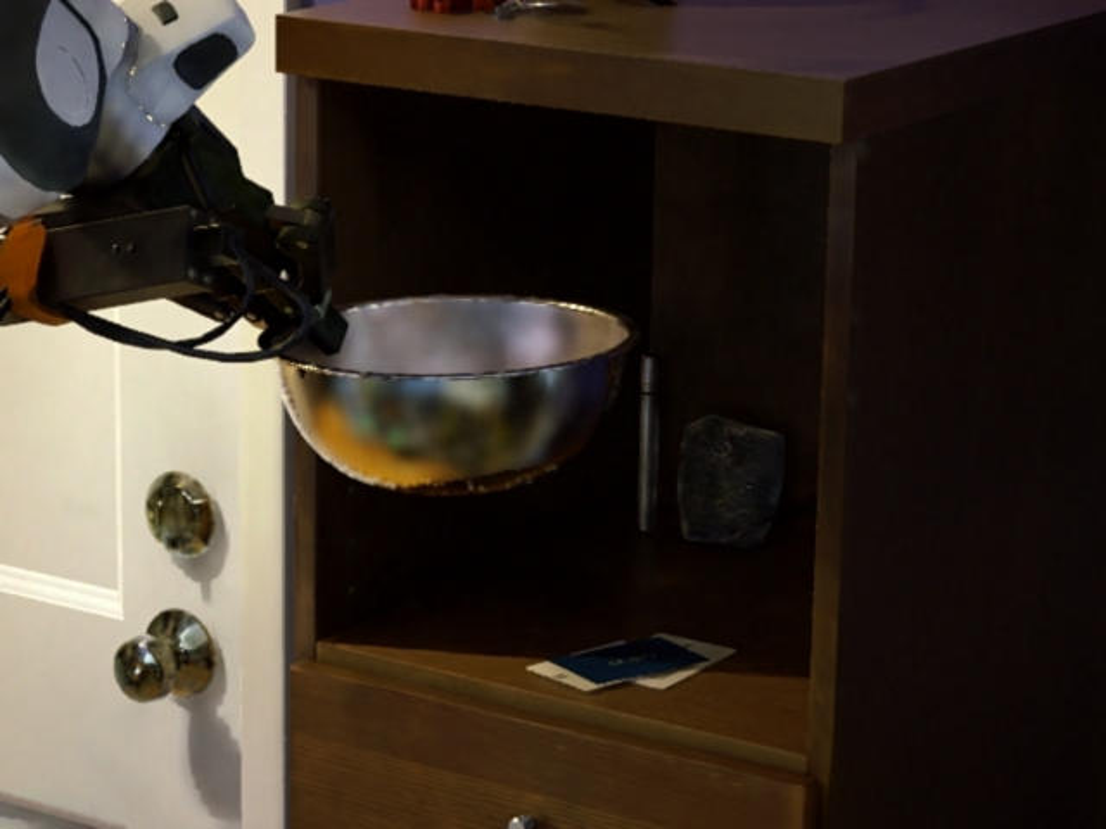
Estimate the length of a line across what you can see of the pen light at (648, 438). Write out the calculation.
True size ≈ 12.2 cm
Endpoints: (646, 530), (651, 352)
Apparent size = √((651 − 646)² + (530 − 352)²) = 178 px
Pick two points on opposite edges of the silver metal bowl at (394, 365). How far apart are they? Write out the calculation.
True size ≈ 16.8 cm
Endpoints: (282, 394), (616, 394)
Apparent size = 616 − 282 = 334 px
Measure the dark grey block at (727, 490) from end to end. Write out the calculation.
True size ≈ 8.2 cm
Endpoints: (721, 543), (737, 421)
Apparent size = √((737 − 721)² + (543 − 421)²) = 123 px
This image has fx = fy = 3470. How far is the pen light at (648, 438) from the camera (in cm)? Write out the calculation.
Depth = focal length × true size ÷ apparent size = 3470 × 12.2 ÷ 178 = 237.8 cm
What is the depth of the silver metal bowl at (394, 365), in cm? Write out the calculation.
Depth = focal length × true size ÷ apparent size = 3470 × 16.8 ÷ 334 = 174.5 cm
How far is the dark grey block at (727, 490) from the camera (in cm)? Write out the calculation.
Depth = focal length × true size ÷ apparent size = 3470 × 8.2 ÷ 123 = 231.3 cm
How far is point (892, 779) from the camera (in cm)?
197.0
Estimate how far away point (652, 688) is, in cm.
201.4
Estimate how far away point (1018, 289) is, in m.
2.013
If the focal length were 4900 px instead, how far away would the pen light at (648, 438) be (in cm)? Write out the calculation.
Depth = focal length × true size ÷ apparent size = 4900 × 12.2 ÷ 178 = 335.8 cm
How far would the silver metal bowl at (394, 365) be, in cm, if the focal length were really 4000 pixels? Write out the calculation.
Depth = focal length × true size ÷ apparent size = 4000 × 16.8 ÷ 334 = 201.2 cm
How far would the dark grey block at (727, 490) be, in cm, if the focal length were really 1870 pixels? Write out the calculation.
Depth = focal length × true size ÷ apparent size = 1870 × 8.2 ÷ 123 = 124.7 cm
